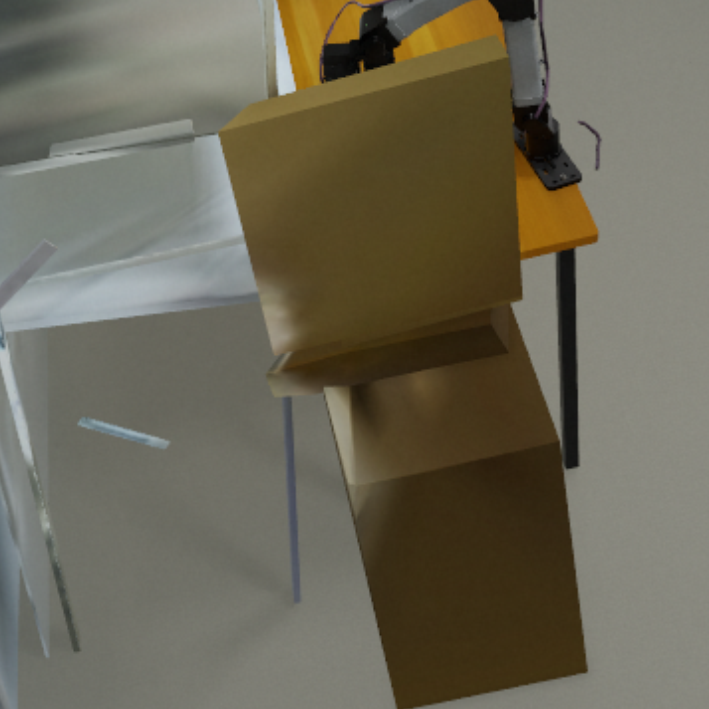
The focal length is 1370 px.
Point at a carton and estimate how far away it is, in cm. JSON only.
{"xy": [473, 467], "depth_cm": 211.9}
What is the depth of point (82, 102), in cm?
209.0
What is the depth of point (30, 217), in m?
2.37
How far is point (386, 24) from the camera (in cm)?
236.1
